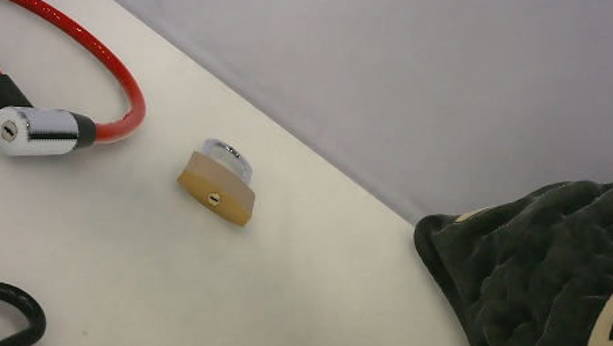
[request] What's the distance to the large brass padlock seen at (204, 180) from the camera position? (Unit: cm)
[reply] 47.4 cm
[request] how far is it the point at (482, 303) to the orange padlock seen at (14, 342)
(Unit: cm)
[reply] 45.1 cm
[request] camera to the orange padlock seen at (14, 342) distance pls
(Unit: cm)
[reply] 24.3 cm
